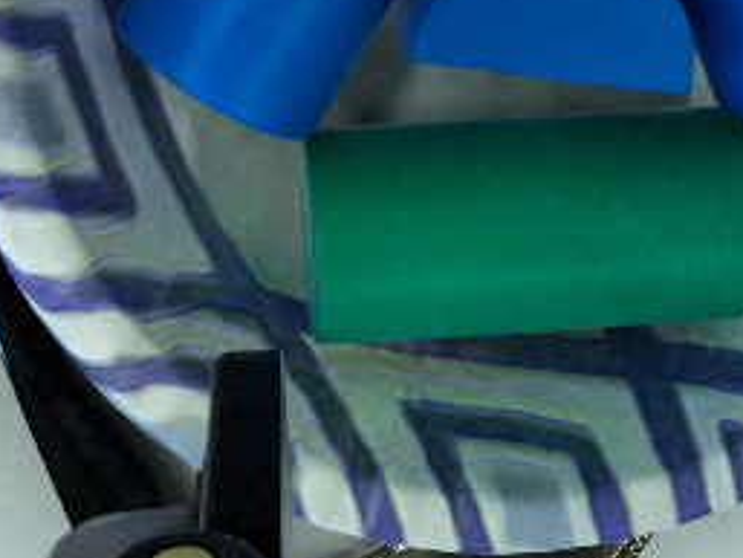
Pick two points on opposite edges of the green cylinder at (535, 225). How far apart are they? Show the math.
Real size ≈ 2.9 cm
Endpoints: (528, 115), (542, 332)
Size in pixels = √((542 - 528)² + (332 - 115)²) = 217 px
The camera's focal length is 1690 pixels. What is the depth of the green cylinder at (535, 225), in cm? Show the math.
Depth = focal length · real size / size in pixels = 1690 · 2.9 / 217 = 22.6 cm
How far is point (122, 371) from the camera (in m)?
0.217
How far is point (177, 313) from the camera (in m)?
0.223
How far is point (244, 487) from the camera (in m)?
0.135
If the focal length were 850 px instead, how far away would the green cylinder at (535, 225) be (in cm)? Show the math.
Depth = focal length · real size / size in pixels = 850 · 2.9 / 217 = 11.4 cm
